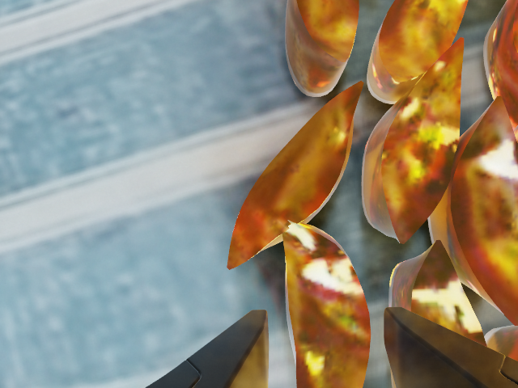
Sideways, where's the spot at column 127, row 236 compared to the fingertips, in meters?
left: 0.068 metres

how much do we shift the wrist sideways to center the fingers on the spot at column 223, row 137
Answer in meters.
left: 0.034 metres

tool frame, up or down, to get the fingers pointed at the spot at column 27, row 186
up

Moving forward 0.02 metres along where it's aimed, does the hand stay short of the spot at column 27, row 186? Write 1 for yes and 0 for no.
1

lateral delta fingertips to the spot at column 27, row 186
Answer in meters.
left: 0.109 metres

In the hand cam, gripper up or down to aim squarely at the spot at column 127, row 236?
up

